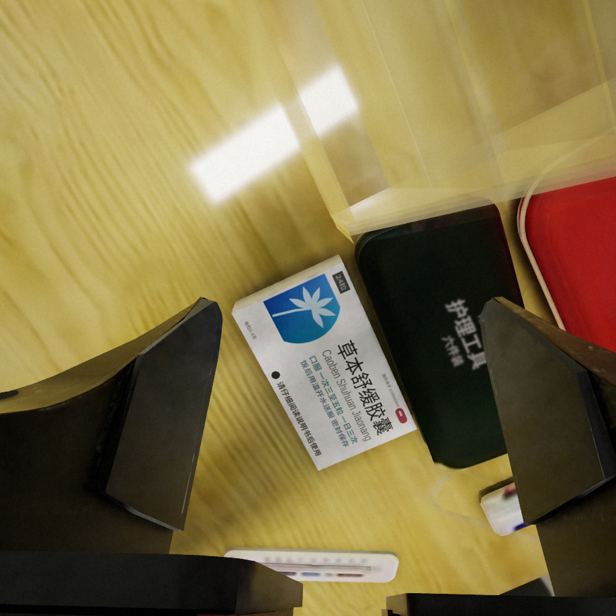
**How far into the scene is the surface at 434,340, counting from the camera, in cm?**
Looks like 28.3cm.

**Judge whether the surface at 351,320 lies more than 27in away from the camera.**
No

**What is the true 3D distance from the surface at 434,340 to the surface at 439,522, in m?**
It comes to 0.175m.

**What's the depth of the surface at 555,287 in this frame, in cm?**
It's about 27.4cm away.

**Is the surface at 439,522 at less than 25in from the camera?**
Yes

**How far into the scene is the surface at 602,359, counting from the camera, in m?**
About 0.090m.

